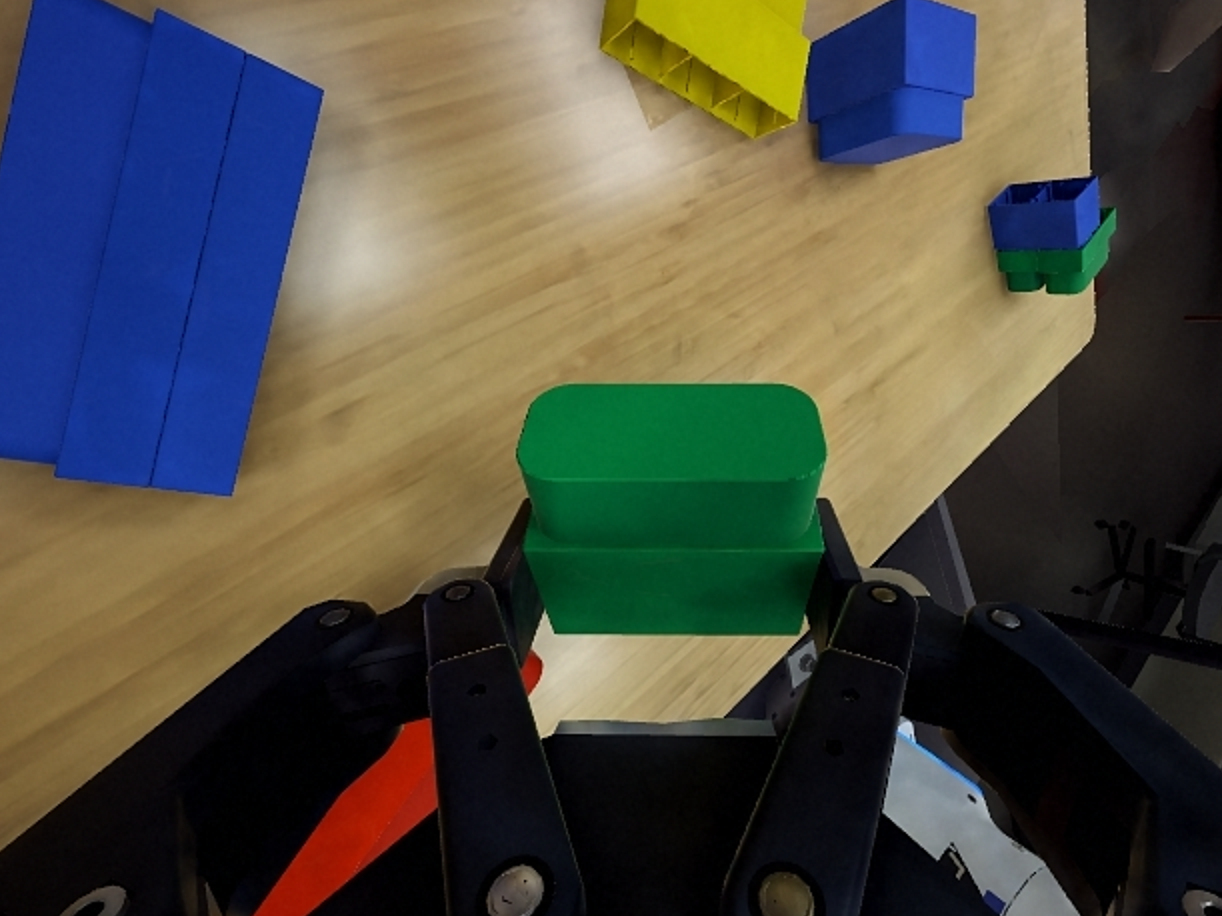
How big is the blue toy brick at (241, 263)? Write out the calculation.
Actual size ~ 12.6 cm
Edge pixels: (191, 491), (285, 70)
Apparent size = sqrt((285 - 191)**2 + (491 - 70)**2) = 431 px
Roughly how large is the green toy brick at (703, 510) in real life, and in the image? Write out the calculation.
Actual size ~ 5.7 cm
Edge pixels: (532, 510), (818, 510)
Apparent size = 818 - 532 = 286 px
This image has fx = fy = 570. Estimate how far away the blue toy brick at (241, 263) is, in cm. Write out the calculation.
Distance from the camera = focal length * actual size / apparent size = 570 * 12.6 / 431 = 16.7 cm
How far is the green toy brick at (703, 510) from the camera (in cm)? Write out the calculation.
Distance from the camera = focal length * actual size / apparent size = 570 * 5.7 / 286 = 11.4 cm
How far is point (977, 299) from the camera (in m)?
0.461
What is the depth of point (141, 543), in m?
0.187
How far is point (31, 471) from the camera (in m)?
0.169
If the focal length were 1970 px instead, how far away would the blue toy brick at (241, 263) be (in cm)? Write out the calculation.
Distance from the camera = focal length * actual size / apparent size = 1970 * 12.6 / 431 = 57.6 cm
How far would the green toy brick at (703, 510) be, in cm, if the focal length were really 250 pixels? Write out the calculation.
Distance from the camera = focal length * actual size / apparent size = 250 * 5.7 / 286 = 5.0 cm
